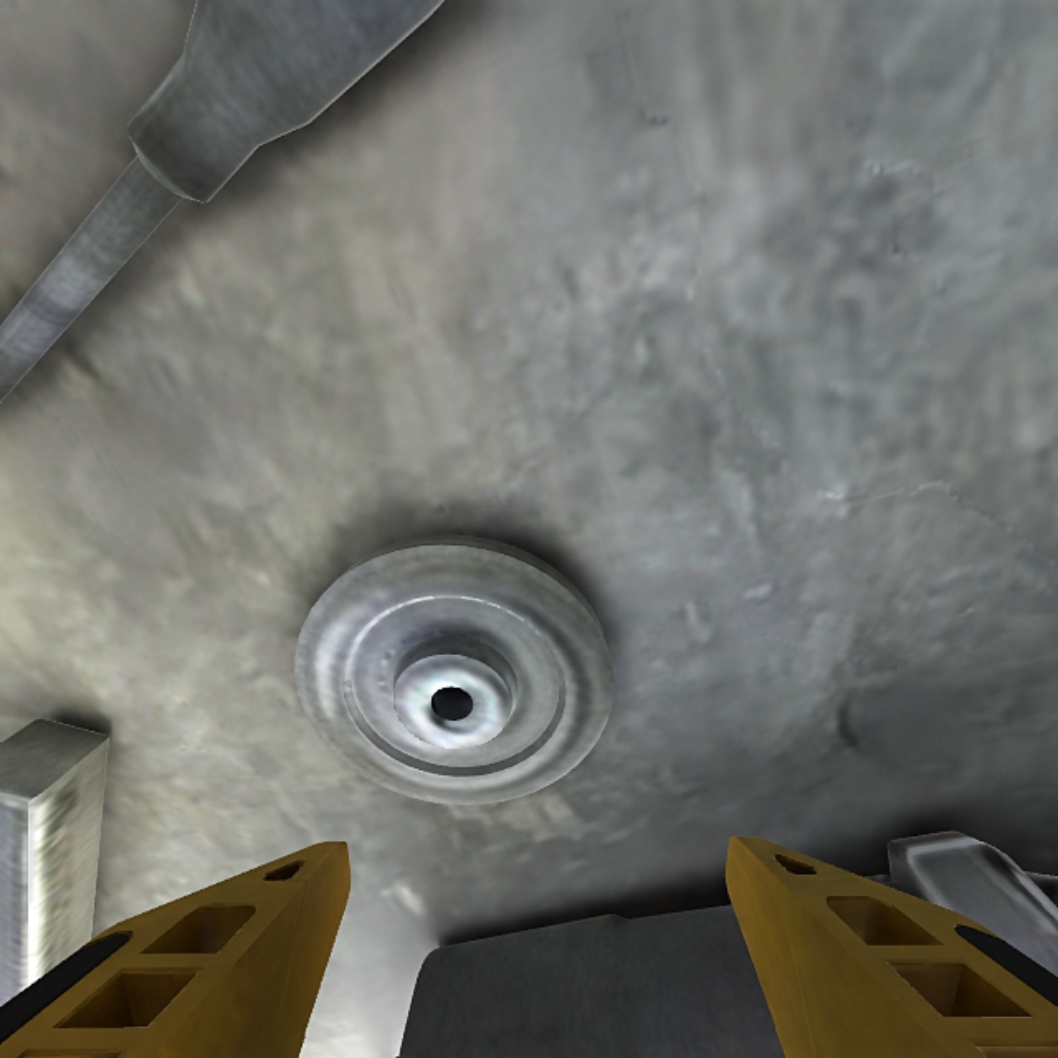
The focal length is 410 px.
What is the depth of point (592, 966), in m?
0.151
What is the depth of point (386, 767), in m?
0.136
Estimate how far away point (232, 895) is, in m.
0.072
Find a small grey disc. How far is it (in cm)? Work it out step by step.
Pixel: (528, 619)
Opposite edges: (294, 669), (613, 669)
Apparent span = 613 − 294 = 319 px
True span ≈ 9.6 cm
Distance from the camera = focal length × true span / apparent span = 410 × 9.6 / 319 = 12.3 cm
